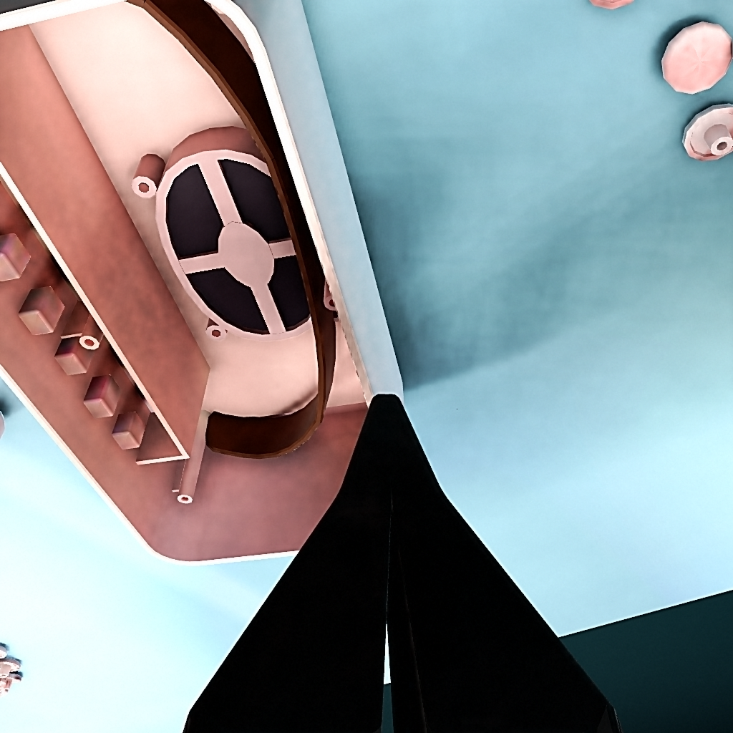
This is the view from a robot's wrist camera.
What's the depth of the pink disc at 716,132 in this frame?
Approximately 7.3 inches.
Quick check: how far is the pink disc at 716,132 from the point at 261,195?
Approximately 4.7 inches.
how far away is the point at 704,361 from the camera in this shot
Approximately 10.0 inches.
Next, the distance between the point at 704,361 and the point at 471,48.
Approximately 5.6 inches.
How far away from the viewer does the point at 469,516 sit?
Approximately 12.8 inches.
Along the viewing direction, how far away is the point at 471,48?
Approximately 7.0 inches.
